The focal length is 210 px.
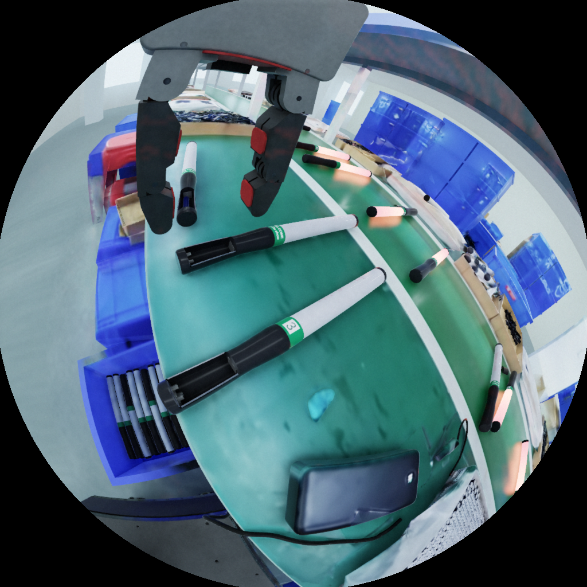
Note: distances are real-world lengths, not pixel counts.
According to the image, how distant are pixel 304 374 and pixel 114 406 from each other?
30.95 inches

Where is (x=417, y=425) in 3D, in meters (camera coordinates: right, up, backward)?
(0.168, -0.179, -0.202)

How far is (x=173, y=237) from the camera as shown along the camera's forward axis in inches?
9.33

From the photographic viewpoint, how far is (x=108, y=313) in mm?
482

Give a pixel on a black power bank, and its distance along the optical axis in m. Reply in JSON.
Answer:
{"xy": [321, 486], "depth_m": 0.115}

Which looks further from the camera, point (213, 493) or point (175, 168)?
point (213, 493)

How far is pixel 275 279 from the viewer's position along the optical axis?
10.07 inches

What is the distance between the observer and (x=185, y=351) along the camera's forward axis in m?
0.172

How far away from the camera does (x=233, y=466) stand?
129mm

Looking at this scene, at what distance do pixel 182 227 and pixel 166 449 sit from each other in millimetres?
732

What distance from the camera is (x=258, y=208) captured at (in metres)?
0.246

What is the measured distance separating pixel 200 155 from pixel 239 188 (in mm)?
189

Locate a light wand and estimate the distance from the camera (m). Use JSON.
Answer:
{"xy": [128, 446], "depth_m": 0.409}

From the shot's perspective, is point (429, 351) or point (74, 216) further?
point (74, 216)

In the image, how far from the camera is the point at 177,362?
0.538 ft

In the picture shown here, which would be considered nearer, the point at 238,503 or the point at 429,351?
the point at 238,503

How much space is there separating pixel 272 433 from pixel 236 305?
13.7cm

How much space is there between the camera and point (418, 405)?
22.0cm

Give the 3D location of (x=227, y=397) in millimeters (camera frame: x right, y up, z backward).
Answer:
(-60, -94, -164)
